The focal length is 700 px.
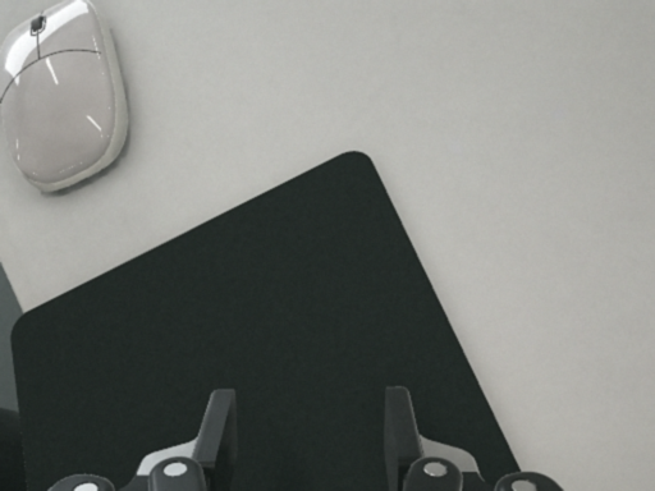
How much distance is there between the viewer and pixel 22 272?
307 mm

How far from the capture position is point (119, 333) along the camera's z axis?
276 millimetres

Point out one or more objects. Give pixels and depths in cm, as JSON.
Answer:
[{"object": "white mouse", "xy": [69, 56], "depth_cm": 32.7}]

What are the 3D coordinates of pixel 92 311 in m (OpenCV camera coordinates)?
(-0.095, 0.027, 0.284)

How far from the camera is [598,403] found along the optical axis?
21.6cm

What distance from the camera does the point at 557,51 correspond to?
0.275 meters

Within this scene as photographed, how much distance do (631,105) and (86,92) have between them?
230 mm

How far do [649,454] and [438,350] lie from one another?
7.0 centimetres

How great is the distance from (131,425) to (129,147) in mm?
129

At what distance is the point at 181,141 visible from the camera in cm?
31.3

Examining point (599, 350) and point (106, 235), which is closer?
point (599, 350)

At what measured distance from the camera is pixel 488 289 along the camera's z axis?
24.2 centimetres

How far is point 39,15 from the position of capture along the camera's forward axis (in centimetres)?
35.8

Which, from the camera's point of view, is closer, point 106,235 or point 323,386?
point 323,386

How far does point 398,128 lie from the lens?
0.282 meters

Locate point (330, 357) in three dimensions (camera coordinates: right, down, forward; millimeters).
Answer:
(1, 39, 245)

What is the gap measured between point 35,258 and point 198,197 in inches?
3.15

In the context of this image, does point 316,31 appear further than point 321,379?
Yes
